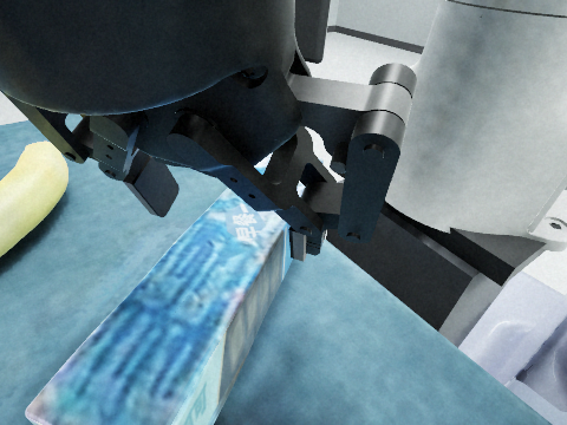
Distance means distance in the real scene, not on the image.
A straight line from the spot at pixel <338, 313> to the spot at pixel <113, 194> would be 21.2 centimetres long.
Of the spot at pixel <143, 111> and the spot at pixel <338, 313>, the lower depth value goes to the spot at pixel <143, 111>.
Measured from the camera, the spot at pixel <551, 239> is 24.3 centimetres away.
